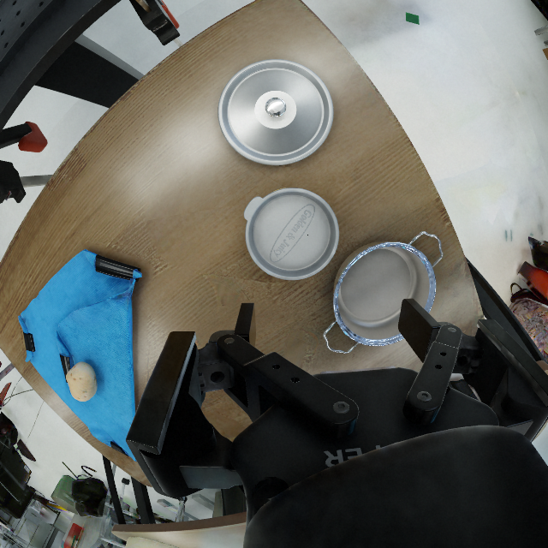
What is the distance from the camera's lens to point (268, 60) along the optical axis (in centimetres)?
19.4

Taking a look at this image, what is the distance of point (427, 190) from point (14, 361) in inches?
24.41

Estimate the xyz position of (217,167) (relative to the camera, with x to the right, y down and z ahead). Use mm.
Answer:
(-49, -92, 230)

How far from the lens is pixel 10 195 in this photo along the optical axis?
0.773 feet

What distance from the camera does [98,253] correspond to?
254 mm

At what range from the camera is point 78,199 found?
0.773 feet

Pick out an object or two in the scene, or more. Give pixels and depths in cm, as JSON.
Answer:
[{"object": "beige potato", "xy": [80, 376], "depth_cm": 26.3}, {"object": "silver pot lid", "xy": [260, 119], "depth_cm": 21.3}]

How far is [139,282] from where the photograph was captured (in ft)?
0.866

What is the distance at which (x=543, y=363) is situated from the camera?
0.161 metres

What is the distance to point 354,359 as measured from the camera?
29.1 cm

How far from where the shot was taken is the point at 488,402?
8.7 centimetres

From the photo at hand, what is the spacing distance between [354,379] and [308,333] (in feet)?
0.632

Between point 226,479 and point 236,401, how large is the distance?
0.045 metres

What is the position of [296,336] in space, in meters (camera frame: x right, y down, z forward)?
(0.023, 0.064, 0.281)

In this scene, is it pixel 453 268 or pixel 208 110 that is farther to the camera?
pixel 453 268

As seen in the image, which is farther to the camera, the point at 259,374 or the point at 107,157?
the point at 107,157

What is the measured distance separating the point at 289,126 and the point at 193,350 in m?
0.194

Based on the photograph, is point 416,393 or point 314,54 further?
point 314,54
